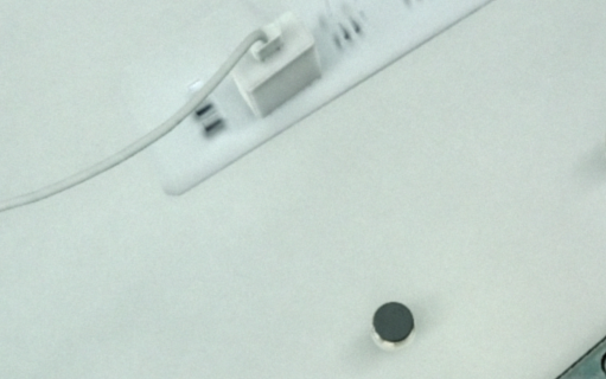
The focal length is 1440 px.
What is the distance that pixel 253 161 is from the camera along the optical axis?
0.73m

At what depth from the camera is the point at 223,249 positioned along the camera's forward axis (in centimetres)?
72.5

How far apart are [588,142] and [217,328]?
20.6 cm

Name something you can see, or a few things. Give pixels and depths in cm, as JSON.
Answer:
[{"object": "white power adapter", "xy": [263, 83], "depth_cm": 69.0}, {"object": "white charger cable", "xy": [266, 44], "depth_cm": 67.3}]

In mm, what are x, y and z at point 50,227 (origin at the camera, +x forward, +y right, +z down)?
(733, -130, 20)

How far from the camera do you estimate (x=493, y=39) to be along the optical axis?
2.427ft

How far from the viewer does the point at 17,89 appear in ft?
2.47

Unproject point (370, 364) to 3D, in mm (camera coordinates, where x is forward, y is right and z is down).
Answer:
(707, 33, 86)

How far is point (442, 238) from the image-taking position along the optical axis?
71.8cm

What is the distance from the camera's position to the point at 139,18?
756 mm

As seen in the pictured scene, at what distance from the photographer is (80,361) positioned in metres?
0.72

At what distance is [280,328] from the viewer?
71.4 cm

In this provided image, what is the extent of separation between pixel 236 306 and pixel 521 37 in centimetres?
19.8

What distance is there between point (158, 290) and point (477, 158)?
173 mm

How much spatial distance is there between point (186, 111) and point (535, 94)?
202 millimetres
